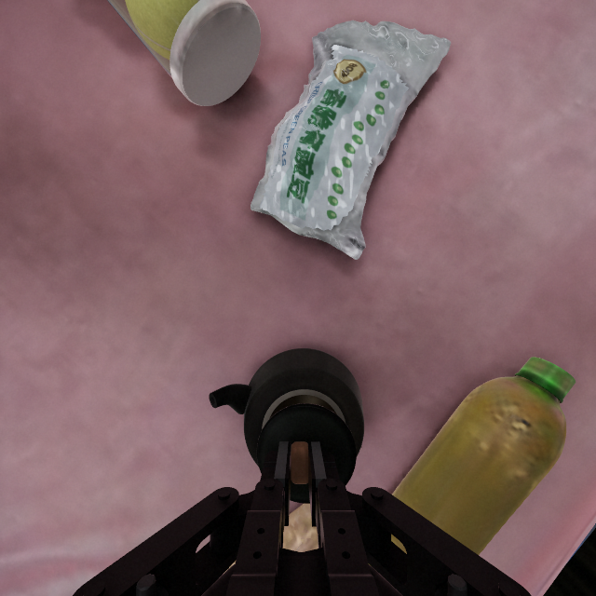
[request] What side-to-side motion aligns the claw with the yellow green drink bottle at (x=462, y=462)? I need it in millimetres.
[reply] 113 mm right
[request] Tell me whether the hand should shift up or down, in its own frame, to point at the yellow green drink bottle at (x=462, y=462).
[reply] down
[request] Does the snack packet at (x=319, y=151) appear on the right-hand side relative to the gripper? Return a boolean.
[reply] true
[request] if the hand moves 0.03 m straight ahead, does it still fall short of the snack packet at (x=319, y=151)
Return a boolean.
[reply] true
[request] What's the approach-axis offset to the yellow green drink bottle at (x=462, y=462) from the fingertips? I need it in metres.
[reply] 0.041 m
